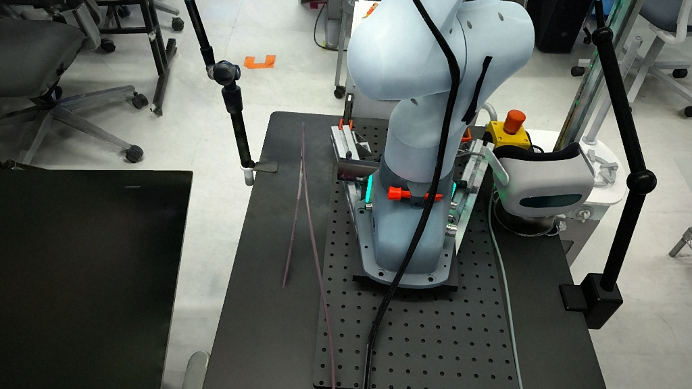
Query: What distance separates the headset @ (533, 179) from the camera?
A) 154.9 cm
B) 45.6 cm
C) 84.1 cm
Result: C
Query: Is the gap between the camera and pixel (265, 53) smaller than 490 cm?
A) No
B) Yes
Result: B
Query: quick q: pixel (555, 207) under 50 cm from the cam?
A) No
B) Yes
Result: A
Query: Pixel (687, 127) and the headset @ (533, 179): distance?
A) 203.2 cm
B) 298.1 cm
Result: A
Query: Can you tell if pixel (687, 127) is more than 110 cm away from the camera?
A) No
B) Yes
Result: B
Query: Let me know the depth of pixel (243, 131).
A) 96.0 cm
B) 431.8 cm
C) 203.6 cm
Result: A
